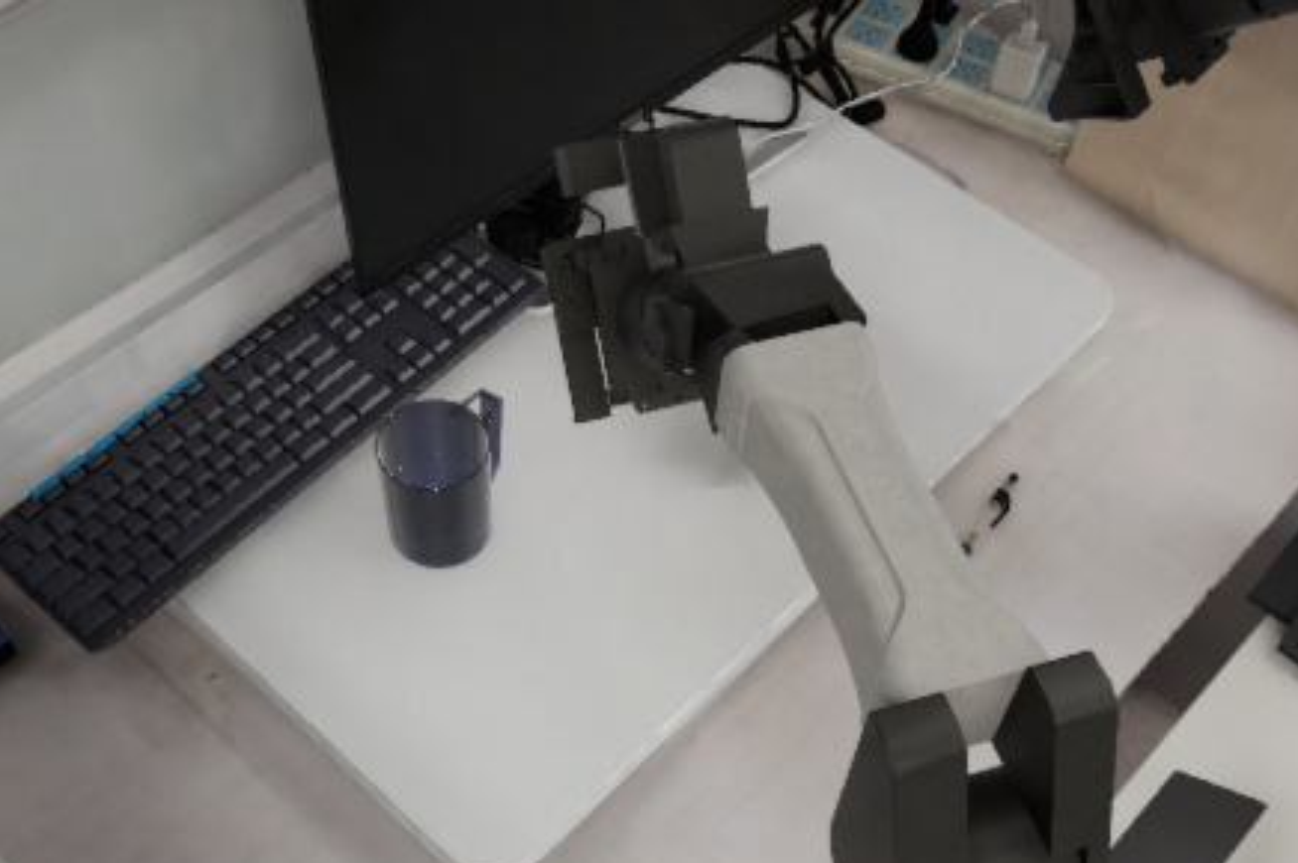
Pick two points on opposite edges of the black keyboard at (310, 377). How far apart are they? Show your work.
True size ≈ 43.1 cm
Endpoints: (33, 599), (485, 238)
Size in the image = √((485 - 33)² + (599 - 238)²) = 578 px
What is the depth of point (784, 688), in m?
1.083
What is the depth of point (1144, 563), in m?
1.156
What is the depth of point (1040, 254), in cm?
126.2
